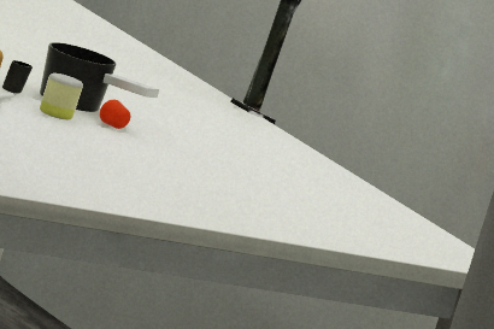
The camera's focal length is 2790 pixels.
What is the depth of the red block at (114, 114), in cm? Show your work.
Real size ≈ 4.2 cm
Edge pixels: (103, 103), (126, 126)
Apparent size = √((126 - 103)² + (126 - 103)²) = 33 px
Distance = focal length · real size / apparent size = 2790 · 4.2 / 33 = 355.1 cm
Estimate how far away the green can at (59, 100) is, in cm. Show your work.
Real size ≈ 5.7 cm
Edge pixels: (54, 118), (67, 76)
Apparent size = √((67 - 54)² + (118 - 76)²) = 44 px
Distance = focal length · real size / apparent size = 2790 · 5.7 / 44 = 361.4 cm
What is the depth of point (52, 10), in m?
4.484
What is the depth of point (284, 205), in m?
3.492
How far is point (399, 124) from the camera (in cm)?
488.8
